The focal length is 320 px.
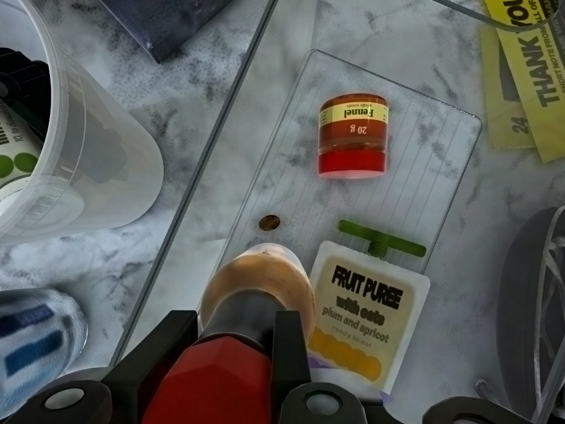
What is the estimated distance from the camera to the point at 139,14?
227 mm

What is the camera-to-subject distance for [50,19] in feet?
0.83

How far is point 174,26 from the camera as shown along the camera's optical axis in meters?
0.23

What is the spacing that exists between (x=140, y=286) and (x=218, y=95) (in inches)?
6.21

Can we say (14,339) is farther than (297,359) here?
Yes

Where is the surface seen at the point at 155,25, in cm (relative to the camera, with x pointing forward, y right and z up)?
(22.7, -8.9, 13.1)

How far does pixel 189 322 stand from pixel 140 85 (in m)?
0.23

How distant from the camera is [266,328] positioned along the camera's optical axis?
0.09 m

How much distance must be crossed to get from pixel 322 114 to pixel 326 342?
0.495 feet

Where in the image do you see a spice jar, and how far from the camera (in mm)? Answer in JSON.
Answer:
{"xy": [353, 120], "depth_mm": 197}

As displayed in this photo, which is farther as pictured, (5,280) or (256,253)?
(5,280)

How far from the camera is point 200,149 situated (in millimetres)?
247

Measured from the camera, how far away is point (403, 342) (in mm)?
216

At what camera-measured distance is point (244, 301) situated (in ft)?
0.33

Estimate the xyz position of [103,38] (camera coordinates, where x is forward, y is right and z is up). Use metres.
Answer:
(0.251, -0.139, 0.135)

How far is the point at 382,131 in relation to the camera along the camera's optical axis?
202mm

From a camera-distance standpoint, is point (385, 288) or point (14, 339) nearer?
point (14, 339)

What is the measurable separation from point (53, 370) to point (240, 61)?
24.8cm
